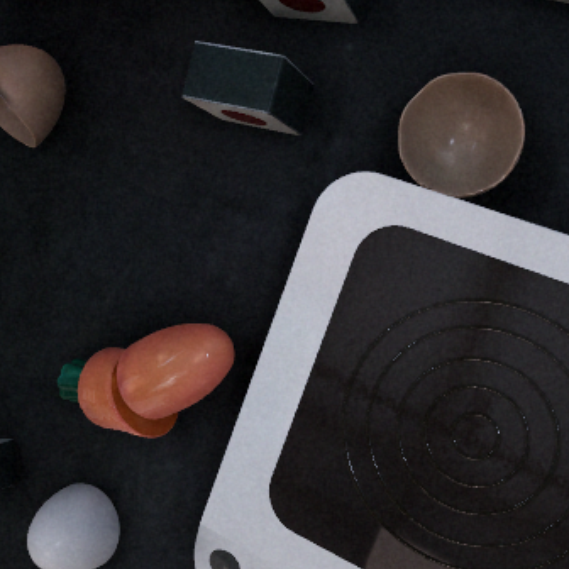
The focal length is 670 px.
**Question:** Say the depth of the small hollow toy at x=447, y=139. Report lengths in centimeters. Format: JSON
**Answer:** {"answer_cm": 25}

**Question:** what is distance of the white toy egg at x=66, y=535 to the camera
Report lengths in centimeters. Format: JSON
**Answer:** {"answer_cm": 28}

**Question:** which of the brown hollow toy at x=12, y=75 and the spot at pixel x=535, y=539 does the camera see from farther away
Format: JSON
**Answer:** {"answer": "brown hollow toy at x=12, y=75"}

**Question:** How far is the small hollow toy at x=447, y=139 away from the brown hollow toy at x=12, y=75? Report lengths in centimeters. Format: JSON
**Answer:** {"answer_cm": 18}

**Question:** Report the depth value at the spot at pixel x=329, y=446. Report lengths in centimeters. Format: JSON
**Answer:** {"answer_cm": 23}

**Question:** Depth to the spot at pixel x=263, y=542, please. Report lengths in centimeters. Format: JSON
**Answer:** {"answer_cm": 24}

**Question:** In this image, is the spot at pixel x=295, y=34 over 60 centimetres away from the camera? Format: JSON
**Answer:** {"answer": false}

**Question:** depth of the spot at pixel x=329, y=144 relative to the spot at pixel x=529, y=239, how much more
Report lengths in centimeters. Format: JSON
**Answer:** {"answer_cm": 6}

